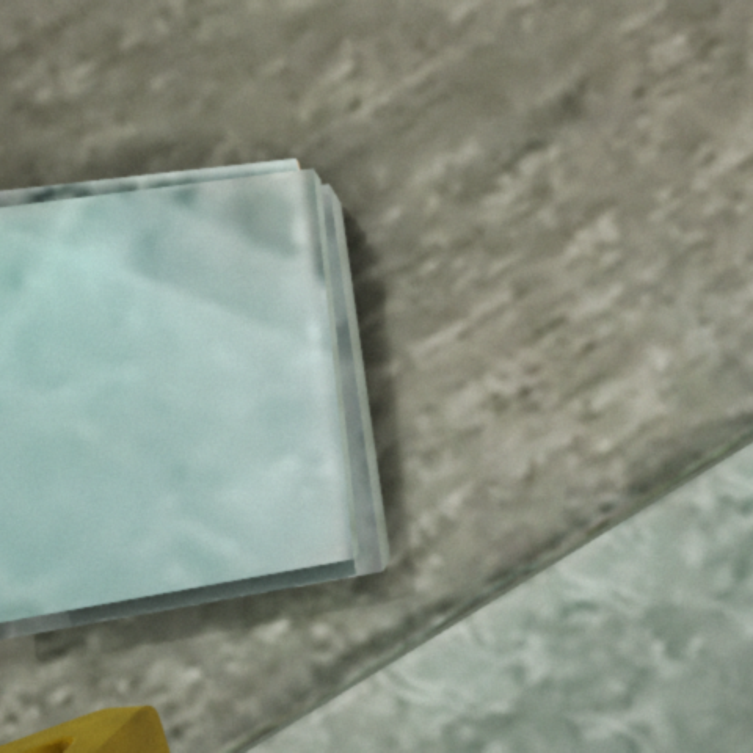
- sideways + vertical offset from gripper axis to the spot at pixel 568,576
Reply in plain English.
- The alignment correction needed for the spot at pixel 568,576 in the gripper frame is 1.3 centimeters to the right and 1.5 centimeters down.
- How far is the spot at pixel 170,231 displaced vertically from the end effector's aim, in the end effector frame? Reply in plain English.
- In the end effector frame, the vertical misalignment between the approach axis and the spot at pixel 170,231 is 4.3 centimeters up.
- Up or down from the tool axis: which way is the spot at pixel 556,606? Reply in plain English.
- For pointing at the spot at pixel 556,606, the required vertical shift in gripper coordinates is down.
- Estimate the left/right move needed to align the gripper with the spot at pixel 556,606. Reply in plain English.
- The horizontal offset in the image from the tool tip to the spot at pixel 556,606 is 1.0 centimeters to the right.
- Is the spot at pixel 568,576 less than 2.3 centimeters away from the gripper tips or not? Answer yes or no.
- no
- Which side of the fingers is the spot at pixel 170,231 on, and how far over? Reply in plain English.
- The TCP must translate sideways to align with the spot at pixel 170,231, by 5.3 centimeters to the left.
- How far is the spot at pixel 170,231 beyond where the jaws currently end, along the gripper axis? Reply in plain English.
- Ignoring sideways offset, the spot at pixel 170,231 is ahead of the fingertips along the gripper's pointing direction by 5.7 centimeters.
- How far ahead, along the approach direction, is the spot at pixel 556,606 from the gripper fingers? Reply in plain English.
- Along where the gripper points, the separation between its tips and the spot at pixel 556,606 is 4.4 centimeters.
